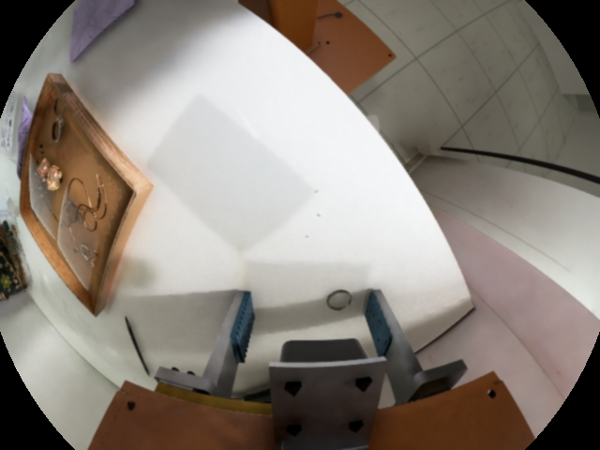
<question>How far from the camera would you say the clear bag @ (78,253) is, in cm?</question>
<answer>11.6 centimeters</answer>
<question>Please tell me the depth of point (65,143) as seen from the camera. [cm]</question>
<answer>9.3 centimeters</answer>
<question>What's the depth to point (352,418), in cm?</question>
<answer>4.0 centimeters</answer>
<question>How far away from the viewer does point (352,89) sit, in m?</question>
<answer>0.615 meters</answer>
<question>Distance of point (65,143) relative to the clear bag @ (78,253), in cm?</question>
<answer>9.2 centimeters</answer>
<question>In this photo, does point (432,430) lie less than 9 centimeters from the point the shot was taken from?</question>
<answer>Yes</answer>
